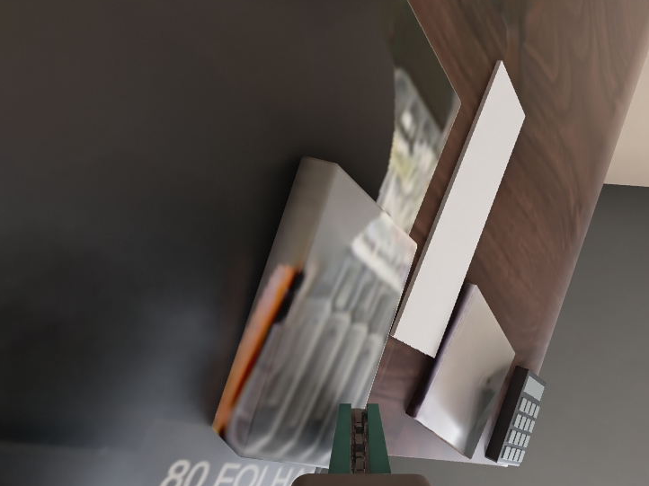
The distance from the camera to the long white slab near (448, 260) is 26.4 centimetres.
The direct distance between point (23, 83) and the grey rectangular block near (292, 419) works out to 11.1 centimetres.
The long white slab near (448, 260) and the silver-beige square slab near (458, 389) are 9.2 centimetres apart.
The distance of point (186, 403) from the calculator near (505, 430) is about 32.3 centimetres.
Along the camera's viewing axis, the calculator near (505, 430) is 37.0 centimetres out.
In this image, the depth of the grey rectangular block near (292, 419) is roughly 14.5 centimetres.
